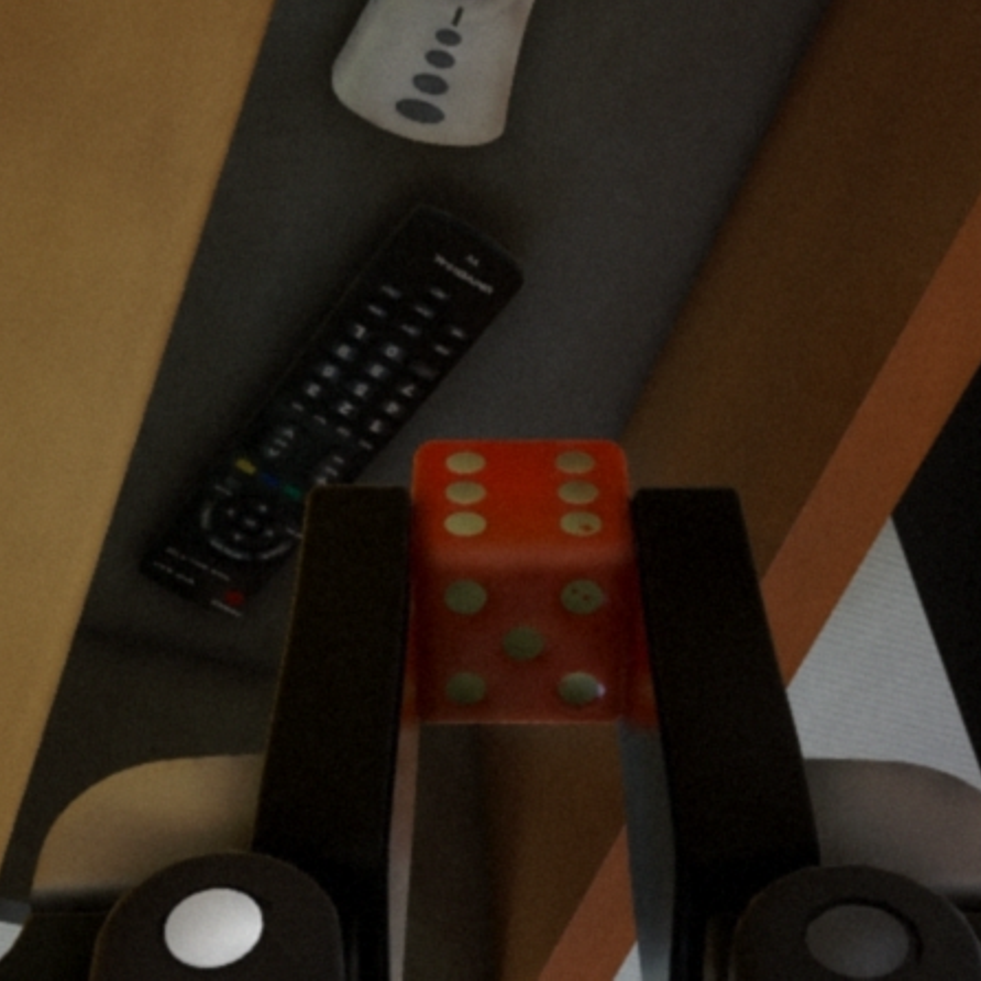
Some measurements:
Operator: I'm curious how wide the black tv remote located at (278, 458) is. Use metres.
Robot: 0.048
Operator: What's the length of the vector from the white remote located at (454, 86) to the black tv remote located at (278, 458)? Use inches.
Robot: 6.7
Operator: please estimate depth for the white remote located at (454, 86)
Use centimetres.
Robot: 62.3
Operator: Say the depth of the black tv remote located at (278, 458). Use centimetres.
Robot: 71.4
